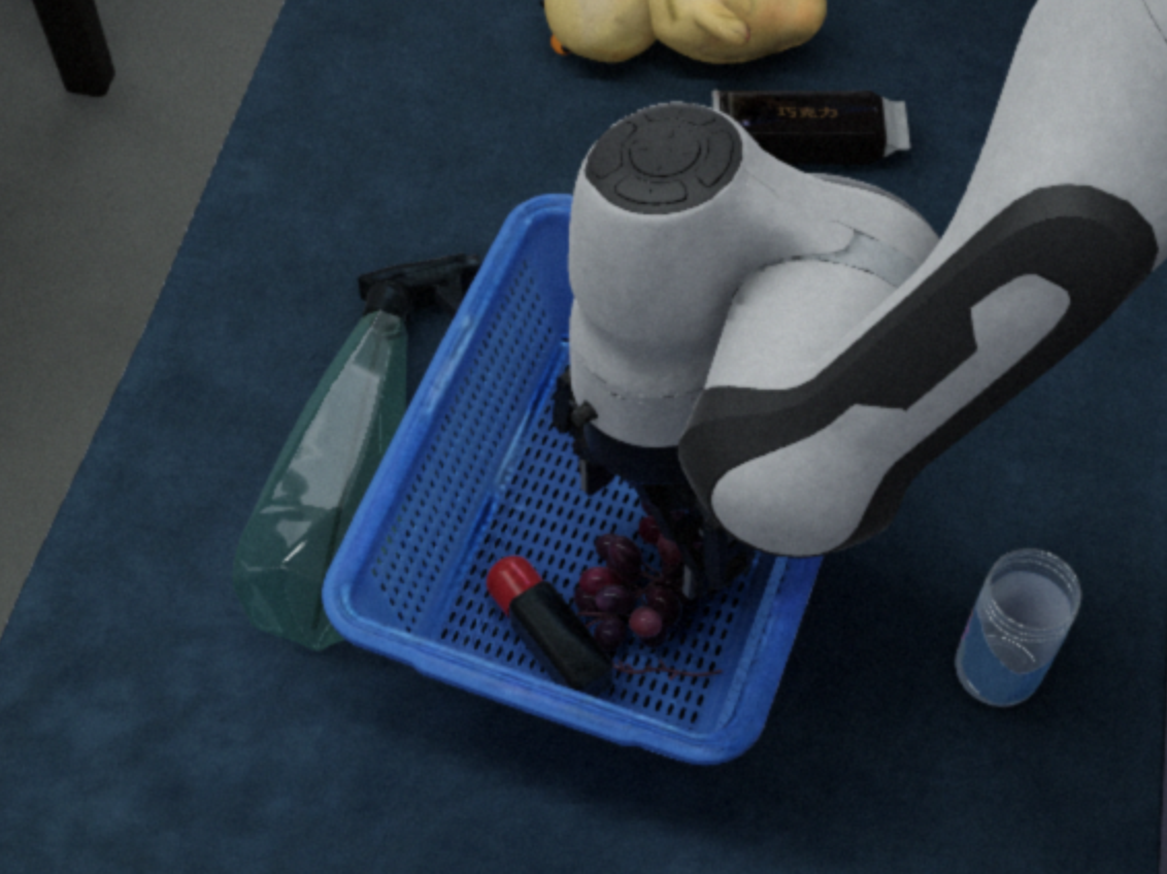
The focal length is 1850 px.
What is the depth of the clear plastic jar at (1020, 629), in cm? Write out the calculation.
True span ≈ 5.4 cm
Endpoints: (973, 606), (1059, 649)
Apparent span = √((1059 − 973)² + (649 − 606)²) = 96 px
Distance = focal length × true span / apparent span = 1850 × 5.4 / 96 = 104.1 cm
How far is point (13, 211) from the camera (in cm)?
229.6
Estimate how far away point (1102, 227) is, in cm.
66.5
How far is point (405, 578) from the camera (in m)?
1.10
